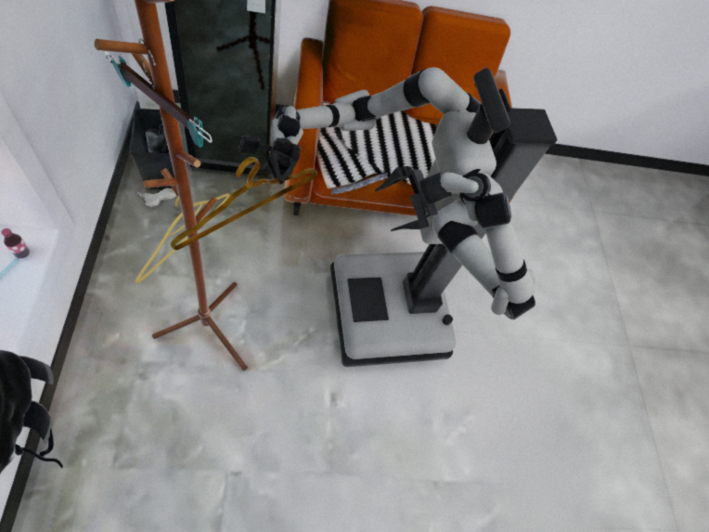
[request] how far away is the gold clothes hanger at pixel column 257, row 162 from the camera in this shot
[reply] about 1.1 m
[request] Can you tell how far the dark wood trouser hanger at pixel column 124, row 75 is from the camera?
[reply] about 1.0 m
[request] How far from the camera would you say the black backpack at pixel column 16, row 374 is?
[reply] about 1.4 m
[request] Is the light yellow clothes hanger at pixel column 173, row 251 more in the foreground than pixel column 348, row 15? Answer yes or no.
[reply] yes
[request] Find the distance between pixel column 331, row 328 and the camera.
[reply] about 2.2 m
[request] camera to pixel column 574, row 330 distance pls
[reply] about 2.5 m
